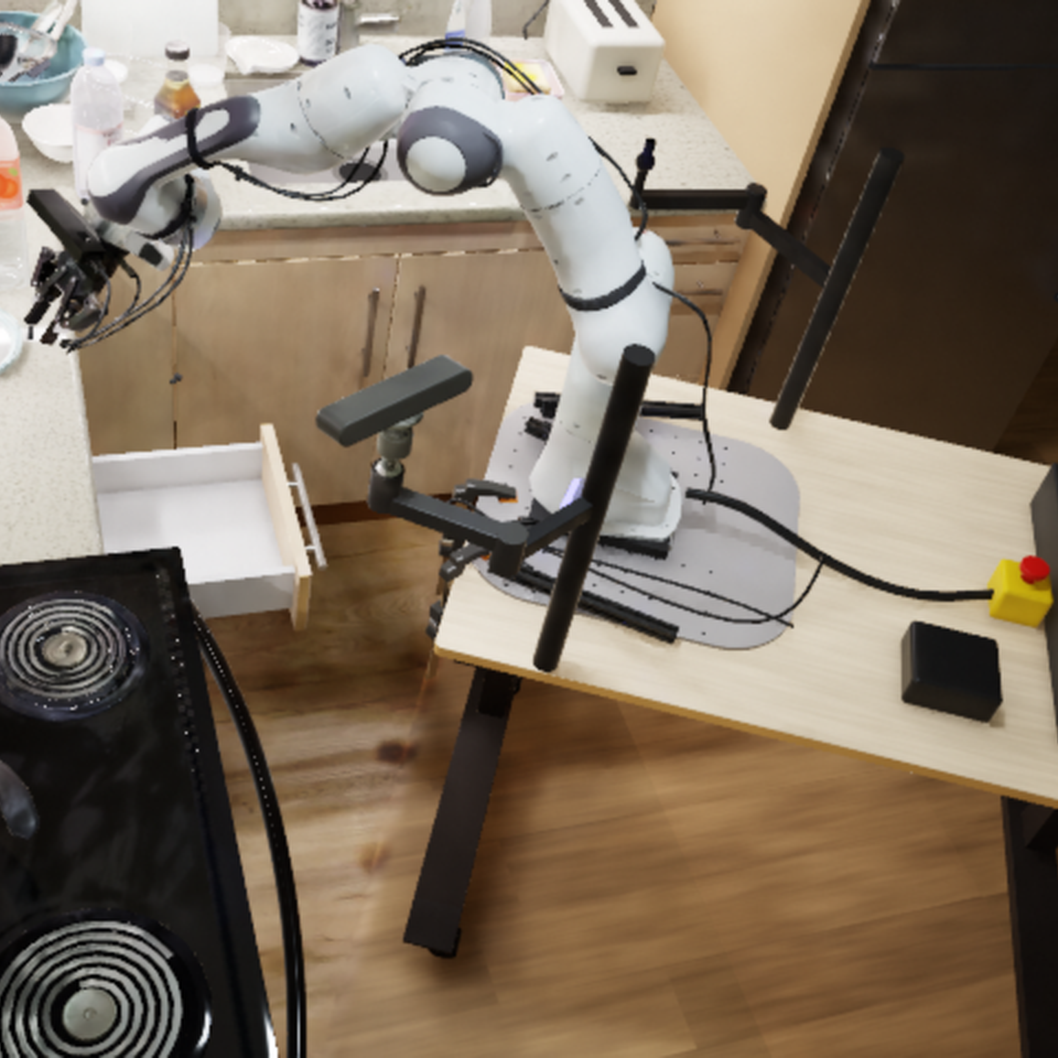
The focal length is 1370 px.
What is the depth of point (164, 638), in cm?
162.8
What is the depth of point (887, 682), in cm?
185.3
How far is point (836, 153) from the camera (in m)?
2.473
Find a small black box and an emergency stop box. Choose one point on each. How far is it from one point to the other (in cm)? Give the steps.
Small black box: pixel (951, 679), depth ≈ 180.0 cm
Emergency stop box: pixel (1032, 600), depth ≈ 191.9 cm
Offset in the image plane ≈ 18.4 cm
Depth offset = 191.9 − 180.0 = 11.9 cm
Distance = √(offset in the image plane² + depth offset²) = √(18.4² + 11.9²) = 21.9 cm
